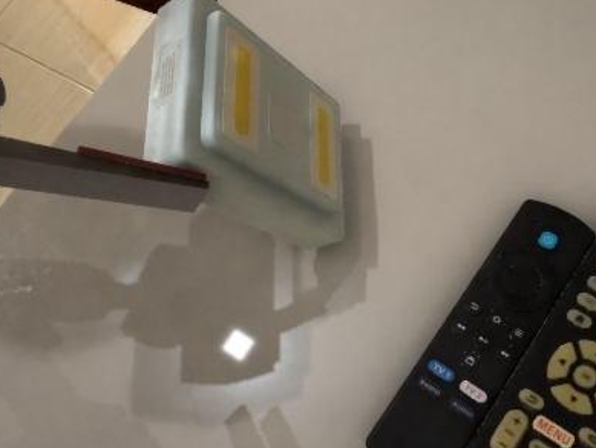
Operator: From where the camera sits, does the point at (183, 192) lie nearer than the point at (431, 327)? Answer yes or no.
Robot: yes
Operator: Which is further into the scene, the small black remote seen at (435, 399) or the point at (330, 62)?
Robot: The point at (330, 62) is the more distant one.
Operator: Tell me how far into the scene the point at (278, 215) sits, measured from the camera.
Robot: Roughly 0.246 meters from the viewpoint.
Operator: Is distance camera to the point at (37, 177) smaller than 0.4 meters? Answer yes or no.
Robot: yes
Operator: How far is the large black remote seen at (567, 441) from where the picture was taken?
Robot: The depth is 0.205 meters.
Operator: How far away from the viewer does the point at (86, 309) sit?
Robot: 0.318 meters from the camera.
